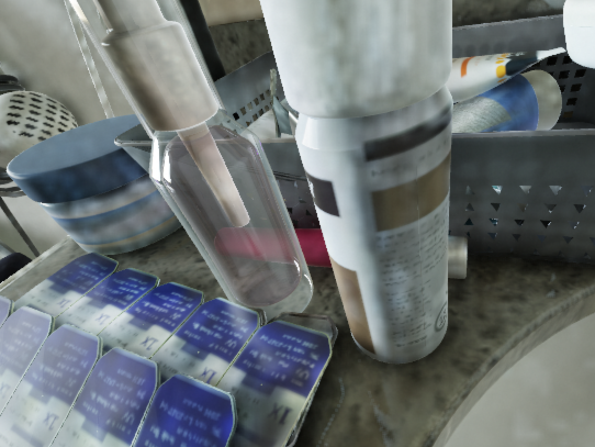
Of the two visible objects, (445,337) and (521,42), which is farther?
(521,42)

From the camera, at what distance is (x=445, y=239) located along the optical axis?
0.278ft

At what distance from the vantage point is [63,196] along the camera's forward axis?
18.6cm

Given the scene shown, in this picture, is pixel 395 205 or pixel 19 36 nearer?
pixel 395 205

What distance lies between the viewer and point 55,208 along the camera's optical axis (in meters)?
0.195

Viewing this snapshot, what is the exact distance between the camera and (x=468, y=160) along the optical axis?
100mm

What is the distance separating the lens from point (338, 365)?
11.4 centimetres

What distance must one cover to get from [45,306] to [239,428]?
0.372ft

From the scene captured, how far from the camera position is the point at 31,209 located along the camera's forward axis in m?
0.701

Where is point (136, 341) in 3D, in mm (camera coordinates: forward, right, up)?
(131, -51, -41)

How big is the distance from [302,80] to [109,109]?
352 millimetres

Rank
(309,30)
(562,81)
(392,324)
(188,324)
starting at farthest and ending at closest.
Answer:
(562,81) → (188,324) → (392,324) → (309,30)

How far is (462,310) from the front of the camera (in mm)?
114

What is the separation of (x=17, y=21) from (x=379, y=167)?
48.6 cm

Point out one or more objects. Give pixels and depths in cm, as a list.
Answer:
- white capped bottle (399, 200): 7.0 cm
- clear spray bottle (249, 219): 10.8 cm
- hair dryer (43, 118): 43.5 cm

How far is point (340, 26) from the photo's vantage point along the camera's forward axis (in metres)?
0.054

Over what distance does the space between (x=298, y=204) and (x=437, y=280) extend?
0.075m

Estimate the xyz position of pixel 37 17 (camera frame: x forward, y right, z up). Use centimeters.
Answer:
(40.1, -23.3, 19.5)
